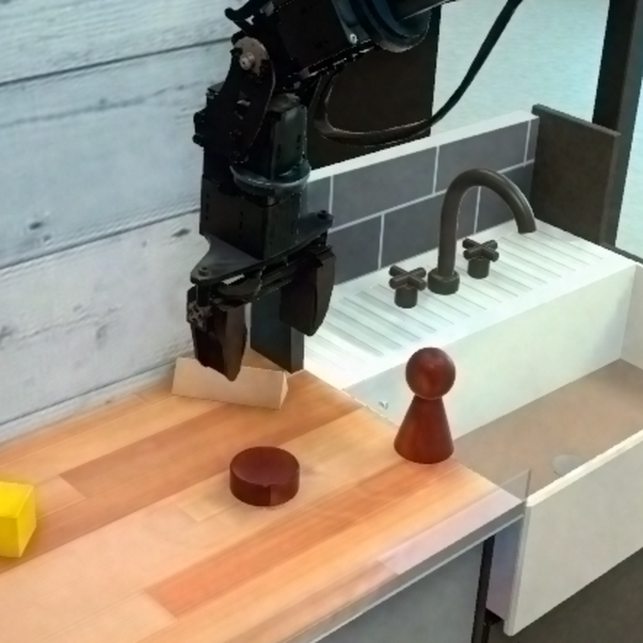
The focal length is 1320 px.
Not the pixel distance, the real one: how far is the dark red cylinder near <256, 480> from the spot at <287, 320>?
Roughly 103 mm.
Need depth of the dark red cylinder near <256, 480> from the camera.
Roughly 775 mm.
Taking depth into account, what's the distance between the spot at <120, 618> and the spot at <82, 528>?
Roughly 81 mm.
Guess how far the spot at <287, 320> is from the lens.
Roughly 737 mm.
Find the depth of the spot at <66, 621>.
Roughly 688 mm.
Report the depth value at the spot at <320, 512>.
Roughly 779 mm.
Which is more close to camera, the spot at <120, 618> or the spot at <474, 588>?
The spot at <120, 618>.
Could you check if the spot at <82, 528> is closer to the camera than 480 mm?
Nope.
